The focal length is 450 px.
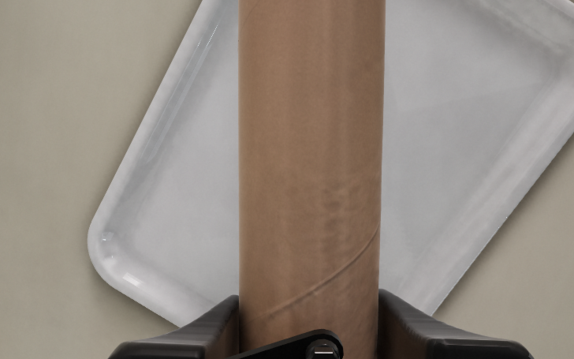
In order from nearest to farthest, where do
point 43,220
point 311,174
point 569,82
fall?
point 311,174 → point 569,82 → point 43,220

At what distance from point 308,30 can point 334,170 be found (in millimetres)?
42

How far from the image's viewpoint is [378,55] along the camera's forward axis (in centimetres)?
14.4

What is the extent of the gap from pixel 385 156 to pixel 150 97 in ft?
0.451

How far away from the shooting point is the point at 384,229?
25.8 centimetres

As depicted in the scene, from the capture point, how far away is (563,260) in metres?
0.253

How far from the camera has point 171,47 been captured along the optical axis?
0.253 meters

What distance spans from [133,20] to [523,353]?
24.1 cm

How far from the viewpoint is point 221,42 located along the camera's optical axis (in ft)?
0.804

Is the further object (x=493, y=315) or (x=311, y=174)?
(x=493, y=315)

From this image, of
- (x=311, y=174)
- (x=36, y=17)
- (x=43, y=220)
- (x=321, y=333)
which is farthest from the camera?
(x=43, y=220)

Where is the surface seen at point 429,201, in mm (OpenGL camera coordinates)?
(79, -12, -252)

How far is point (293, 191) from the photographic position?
5.37 inches

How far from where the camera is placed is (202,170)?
0.263 meters

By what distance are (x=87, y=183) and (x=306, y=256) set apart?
7.46 inches

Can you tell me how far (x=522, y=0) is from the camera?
0.719ft

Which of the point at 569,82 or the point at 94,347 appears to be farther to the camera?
the point at 94,347

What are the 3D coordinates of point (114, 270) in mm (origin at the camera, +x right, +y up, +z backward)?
(-104, -55, -274)

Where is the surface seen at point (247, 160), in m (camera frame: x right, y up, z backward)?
(-0.013, 0.006, -0.146)

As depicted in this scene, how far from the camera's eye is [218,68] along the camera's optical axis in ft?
0.818

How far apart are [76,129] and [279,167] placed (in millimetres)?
182

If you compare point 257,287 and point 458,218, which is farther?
point 458,218

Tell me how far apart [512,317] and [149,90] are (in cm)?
24.8
